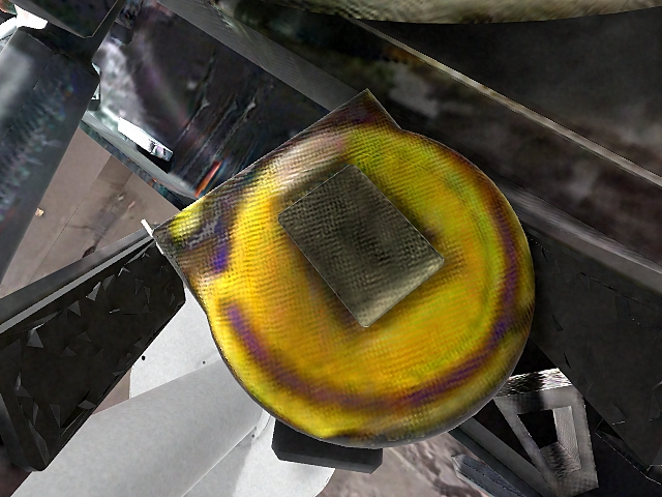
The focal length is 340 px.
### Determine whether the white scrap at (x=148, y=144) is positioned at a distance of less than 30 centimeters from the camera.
yes

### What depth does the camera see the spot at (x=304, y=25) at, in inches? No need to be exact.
around 4 inches

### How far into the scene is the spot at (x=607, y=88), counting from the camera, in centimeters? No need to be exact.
around 10 centimeters

